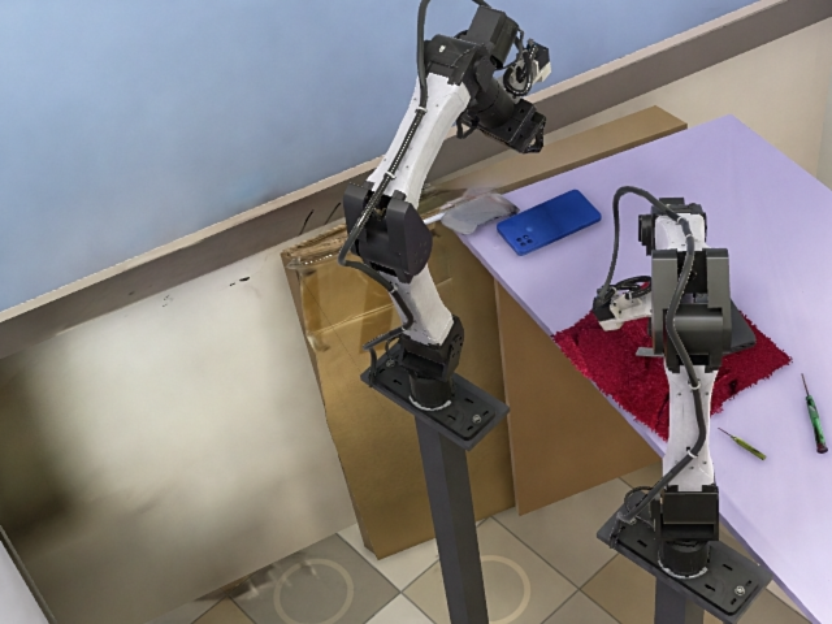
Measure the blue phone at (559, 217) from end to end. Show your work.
Real size ≈ 16.5 cm
Edges: (505, 241), (591, 203)
Size in pixels = sqrt((591 - 505)^2 + (241 - 203)^2) = 94 px
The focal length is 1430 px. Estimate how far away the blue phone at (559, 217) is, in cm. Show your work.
Depth = focal length * real size / size in pixels = 1430 * 16.5 / 94 = 251.0 cm
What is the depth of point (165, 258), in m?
2.345
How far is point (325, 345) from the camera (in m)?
2.551
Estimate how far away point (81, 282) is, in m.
2.296
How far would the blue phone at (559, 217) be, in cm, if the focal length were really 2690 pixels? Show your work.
Depth = focal length * real size / size in pixels = 2690 * 16.5 / 94 = 472.2 cm
